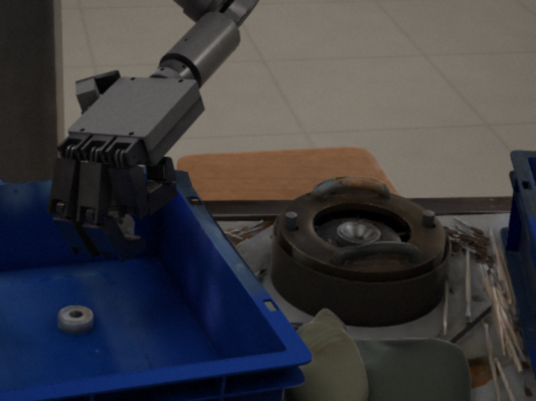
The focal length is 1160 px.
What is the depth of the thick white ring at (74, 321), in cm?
122.4
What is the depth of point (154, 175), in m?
1.125
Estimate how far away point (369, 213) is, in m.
1.415
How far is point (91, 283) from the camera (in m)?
1.307
